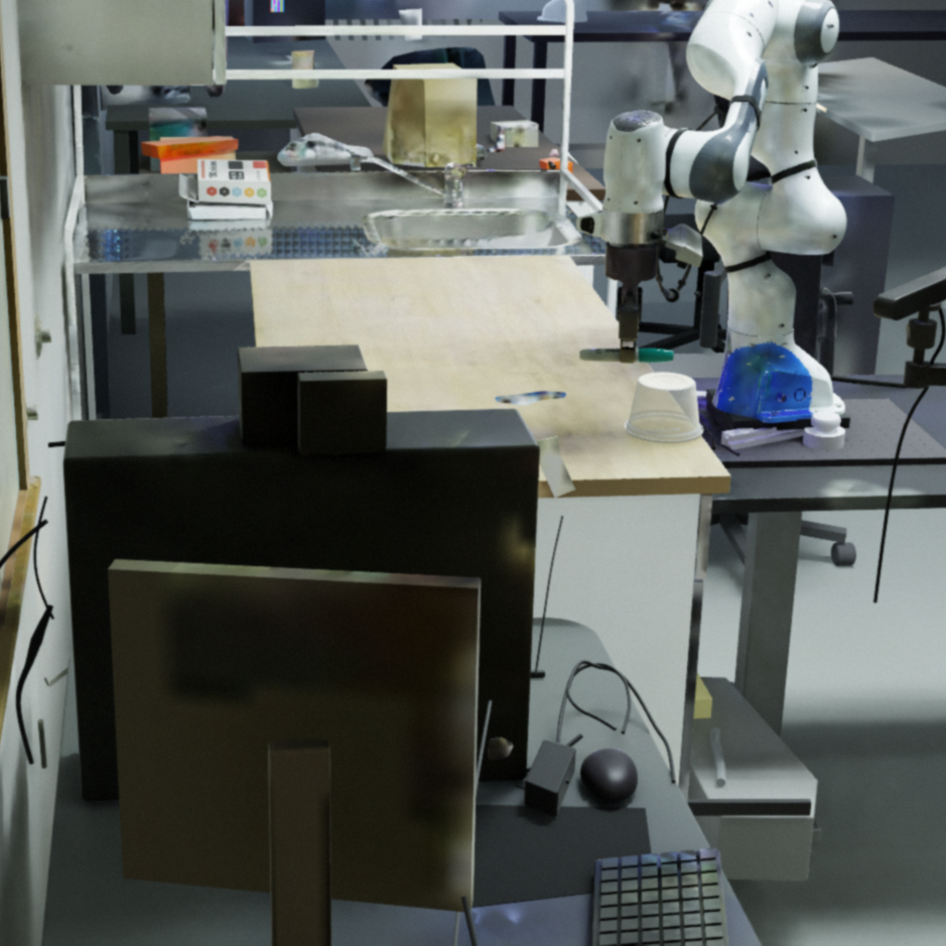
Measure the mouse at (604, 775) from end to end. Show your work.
Real size: about 6.6 cm
Endpoints: (580, 775), (637, 775)
Size in the image = 637 - 580 = 57 px
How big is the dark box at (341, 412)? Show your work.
Real size: about 9.4 cm
Endpoints: (298, 413), (386, 412)
Size in the image = sqrt((386 - 298)^2 + (413 - 412)^2) = 88 px
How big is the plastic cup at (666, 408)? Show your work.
Real size: about 9.7 cm
Endpoints: (631, 408), (698, 408)
Size in the image = 698 - 631 = 67 px
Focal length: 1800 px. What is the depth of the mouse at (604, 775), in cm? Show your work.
Distance = focal length * real size / size in the image = 1800 * 6.6 / 57 = 208.4 cm
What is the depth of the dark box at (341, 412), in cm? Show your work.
Distance = focal length * real size / size in the image = 1800 * 9.4 / 88 = 192.3 cm
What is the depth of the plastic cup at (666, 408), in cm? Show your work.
Distance = focal length * real size / size in the image = 1800 * 9.7 / 67 = 260.6 cm
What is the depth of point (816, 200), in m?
2.942
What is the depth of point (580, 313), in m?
3.273
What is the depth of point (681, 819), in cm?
203.8
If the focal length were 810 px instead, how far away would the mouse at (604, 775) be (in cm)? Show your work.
Distance = focal length * real size / size in the image = 810 * 6.6 / 57 = 93.8 cm
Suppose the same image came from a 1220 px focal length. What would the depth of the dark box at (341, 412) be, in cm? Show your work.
Distance = focal length * real size / size in the image = 1220 * 9.4 / 88 = 130.3 cm
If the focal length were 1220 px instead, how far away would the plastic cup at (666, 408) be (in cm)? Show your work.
Distance = focal length * real size / size in the image = 1220 * 9.7 / 67 = 176.6 cm
